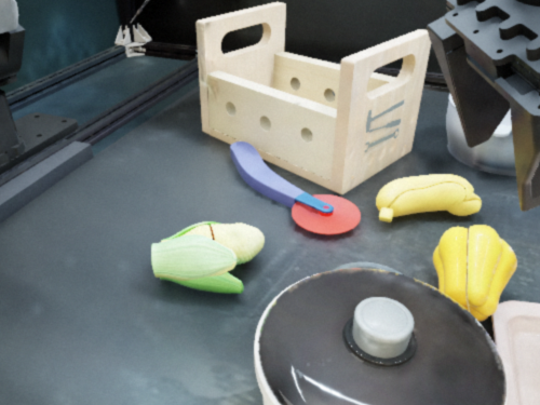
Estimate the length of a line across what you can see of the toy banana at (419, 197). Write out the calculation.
Physical size ≈ 8.0 cm
Edge pixels: (376, 201), (472, 193)
Apparent size = √((472 - 376)² + (201 - 193)²) = 96 px
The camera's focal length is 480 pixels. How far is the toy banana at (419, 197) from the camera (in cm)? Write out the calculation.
Distance = focal length · physical size / apparent size = 480 · 8.0 / 96 = 40.0 cm
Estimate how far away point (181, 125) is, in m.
0.59
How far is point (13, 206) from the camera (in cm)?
43.9
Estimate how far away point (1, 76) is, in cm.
43.1
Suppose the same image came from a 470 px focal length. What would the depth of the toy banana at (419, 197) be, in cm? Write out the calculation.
Distance = focal length · physical size / apparent size = 470 · 8.0 / 96 = 39.2 cm
